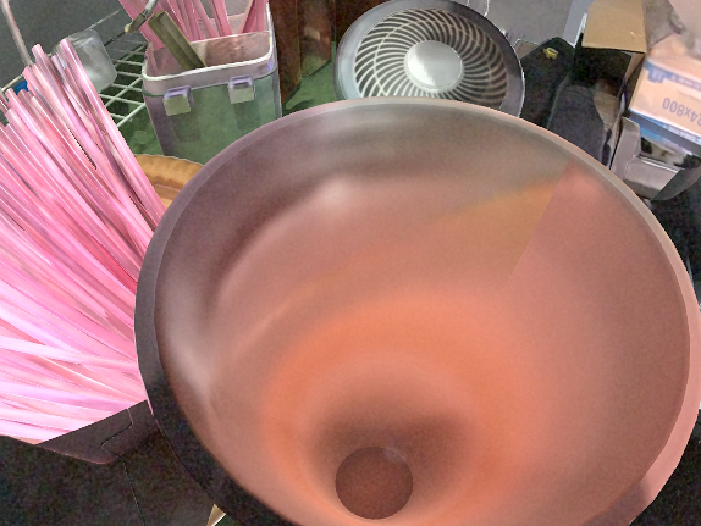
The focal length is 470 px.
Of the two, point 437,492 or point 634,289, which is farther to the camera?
point 437,492

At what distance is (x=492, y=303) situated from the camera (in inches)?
4.59

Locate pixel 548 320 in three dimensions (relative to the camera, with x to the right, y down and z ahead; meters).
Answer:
(0.046, 0.013, 0.101)

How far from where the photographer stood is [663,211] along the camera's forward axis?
26.9 cm

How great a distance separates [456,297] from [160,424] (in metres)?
0.090

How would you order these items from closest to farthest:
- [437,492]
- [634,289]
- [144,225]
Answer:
[634,289] → [437,492] → [144,225]

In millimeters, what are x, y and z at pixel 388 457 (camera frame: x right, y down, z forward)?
(17, 89, 200)

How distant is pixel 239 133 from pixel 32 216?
15.8 cm

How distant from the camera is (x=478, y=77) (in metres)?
0.424

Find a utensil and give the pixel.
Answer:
(180, 46)

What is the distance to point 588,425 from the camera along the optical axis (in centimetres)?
7.6

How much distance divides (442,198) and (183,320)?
64 mm

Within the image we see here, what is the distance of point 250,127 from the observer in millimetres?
325

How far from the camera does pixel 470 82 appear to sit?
0.422 m

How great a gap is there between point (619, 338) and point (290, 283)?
0.073m

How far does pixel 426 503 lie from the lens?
152mm

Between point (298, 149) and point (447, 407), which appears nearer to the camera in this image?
point (298, 149)

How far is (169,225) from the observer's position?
0.069m
